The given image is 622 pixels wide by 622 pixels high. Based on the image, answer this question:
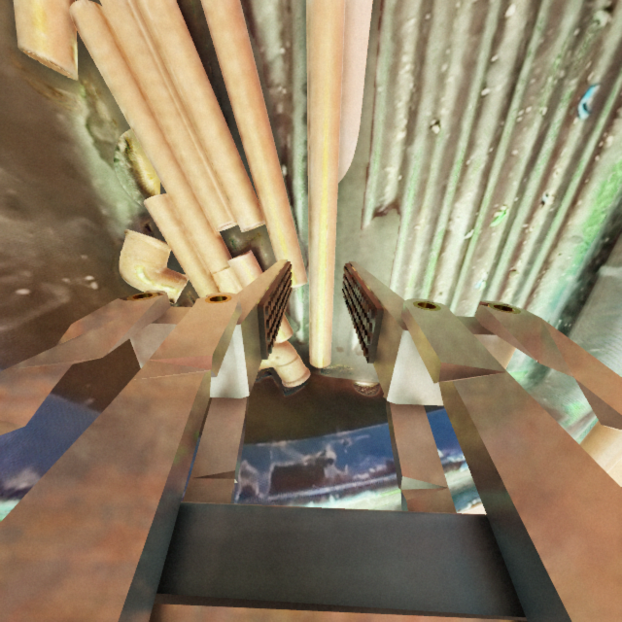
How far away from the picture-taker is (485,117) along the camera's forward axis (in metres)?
0.125

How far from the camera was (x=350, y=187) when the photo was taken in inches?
5.66

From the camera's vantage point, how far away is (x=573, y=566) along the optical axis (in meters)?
0.012

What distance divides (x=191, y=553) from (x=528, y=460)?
2.8cm

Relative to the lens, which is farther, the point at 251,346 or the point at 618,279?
the point at 618,279

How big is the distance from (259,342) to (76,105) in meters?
0.202

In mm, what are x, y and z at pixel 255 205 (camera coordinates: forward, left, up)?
(140, 38, 71)

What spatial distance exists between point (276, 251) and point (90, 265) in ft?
0.412

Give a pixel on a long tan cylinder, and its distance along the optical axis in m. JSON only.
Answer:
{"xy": [120, 66], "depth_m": 0.114}

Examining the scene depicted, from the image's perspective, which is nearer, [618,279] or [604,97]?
[604,97]

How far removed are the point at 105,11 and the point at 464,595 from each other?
0.748 feet

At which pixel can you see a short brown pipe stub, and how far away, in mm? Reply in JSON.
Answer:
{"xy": [43, 36], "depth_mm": 103}

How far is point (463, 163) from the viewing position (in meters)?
0.134

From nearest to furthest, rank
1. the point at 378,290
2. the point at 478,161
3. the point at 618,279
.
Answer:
1. the point at 378,290
2. the point at 478,161
3. the point at 618,279

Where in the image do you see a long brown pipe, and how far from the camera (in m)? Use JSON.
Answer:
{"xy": [321, 152], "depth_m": 0.122}

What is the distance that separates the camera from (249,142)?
122 millimetres

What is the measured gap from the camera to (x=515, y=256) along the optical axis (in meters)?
0.156

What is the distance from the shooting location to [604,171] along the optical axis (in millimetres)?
134

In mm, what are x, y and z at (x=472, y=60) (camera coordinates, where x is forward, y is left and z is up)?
(115, -90, 138)

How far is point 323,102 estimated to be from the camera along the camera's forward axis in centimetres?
11.3
